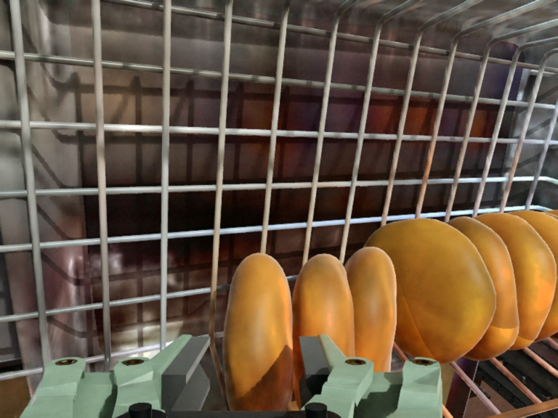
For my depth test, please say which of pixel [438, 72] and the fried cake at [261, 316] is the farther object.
pixel [438, 72]

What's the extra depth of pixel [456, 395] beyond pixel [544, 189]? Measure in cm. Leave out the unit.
13.5

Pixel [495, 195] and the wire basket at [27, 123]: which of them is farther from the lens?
pixel [495, 195]

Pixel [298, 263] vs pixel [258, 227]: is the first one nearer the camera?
nope

